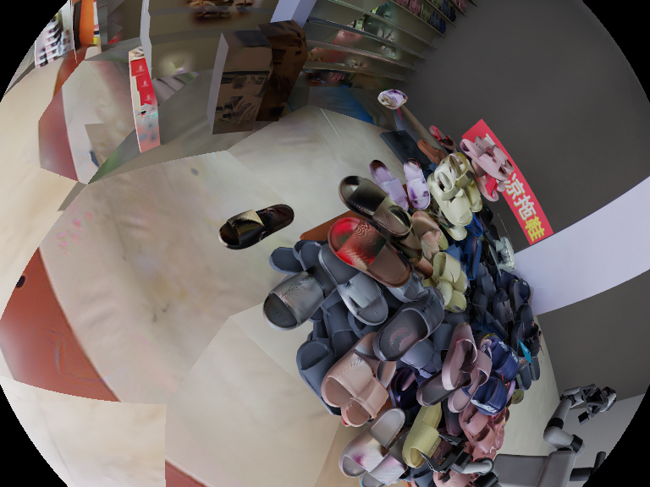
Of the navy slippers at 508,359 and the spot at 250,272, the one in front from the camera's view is the navy slippers at 508,359.
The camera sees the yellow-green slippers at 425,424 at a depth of 52.3 cm.
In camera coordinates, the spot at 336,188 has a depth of 205.4 cm.
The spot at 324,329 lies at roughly 67.9 cm from the camera.
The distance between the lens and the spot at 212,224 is 146.3 cm.
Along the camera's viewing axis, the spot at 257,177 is 175.7 cm out.
